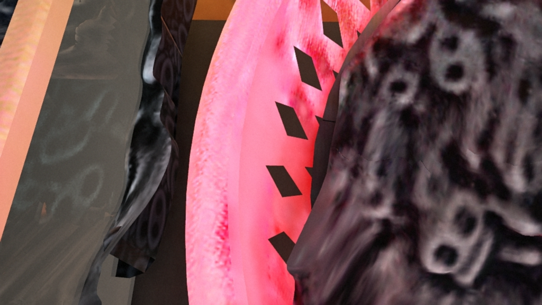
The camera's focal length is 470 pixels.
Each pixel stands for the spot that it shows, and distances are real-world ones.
| pixel (313, 158) → pixel (262, 244) length | 4.9 cm. |
| pixel (313, 158) observed depth | 16.8 cm. |
| pixel (208, 98) distance to camera | 12.7 cm. |
| viewer distance to pixel (381, 59) | 16.6 cm. |
